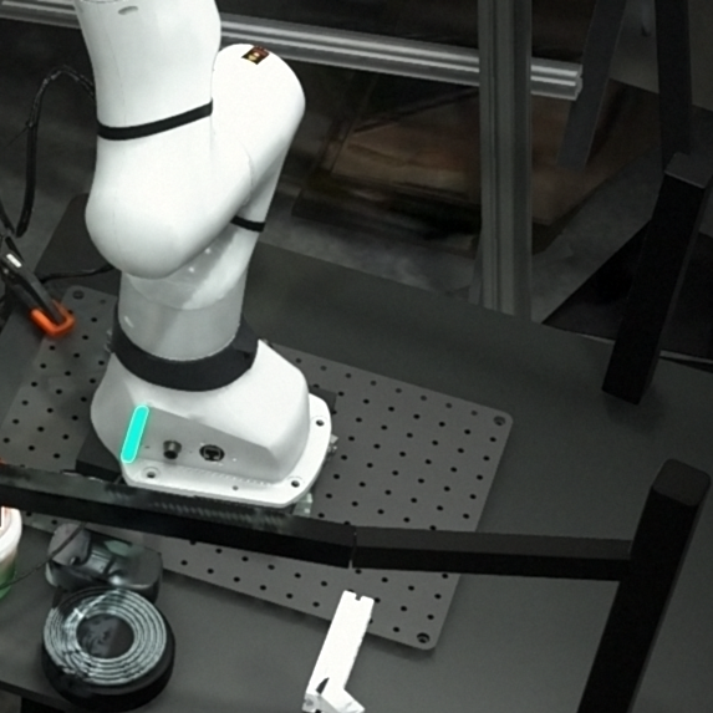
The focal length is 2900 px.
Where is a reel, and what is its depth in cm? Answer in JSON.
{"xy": [120, 651], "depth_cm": 257.6}
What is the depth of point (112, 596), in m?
2.610
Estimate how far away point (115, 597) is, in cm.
260.7
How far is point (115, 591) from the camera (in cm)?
261.4
